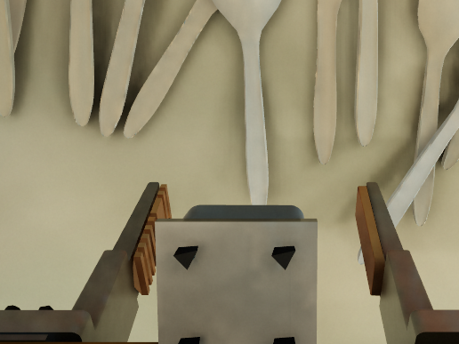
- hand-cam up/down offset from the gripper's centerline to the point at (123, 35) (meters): 0.044 up
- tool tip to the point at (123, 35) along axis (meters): 0.057
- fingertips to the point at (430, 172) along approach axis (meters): 0.056
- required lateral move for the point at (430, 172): right
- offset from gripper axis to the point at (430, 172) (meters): 0.080 right, 0.027 down
